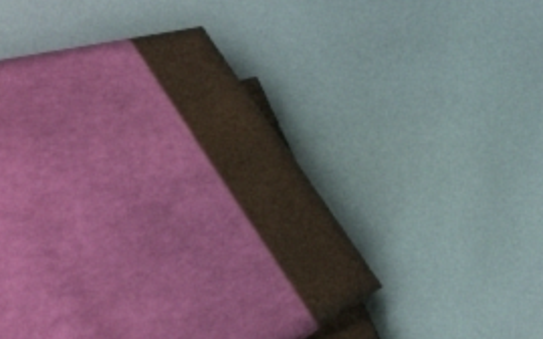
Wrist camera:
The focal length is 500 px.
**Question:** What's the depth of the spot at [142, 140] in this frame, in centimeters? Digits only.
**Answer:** 15.6

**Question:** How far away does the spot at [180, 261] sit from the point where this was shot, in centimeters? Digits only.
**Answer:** 13.9

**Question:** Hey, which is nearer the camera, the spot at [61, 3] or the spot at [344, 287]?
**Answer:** spot at [344, 287]

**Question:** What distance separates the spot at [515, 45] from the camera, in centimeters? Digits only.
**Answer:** 19.4

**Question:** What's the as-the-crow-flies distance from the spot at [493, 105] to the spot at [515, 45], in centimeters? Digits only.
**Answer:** 3.2

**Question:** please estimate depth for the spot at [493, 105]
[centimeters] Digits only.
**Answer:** 18.2

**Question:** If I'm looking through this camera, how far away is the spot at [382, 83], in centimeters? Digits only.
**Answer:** 18.8

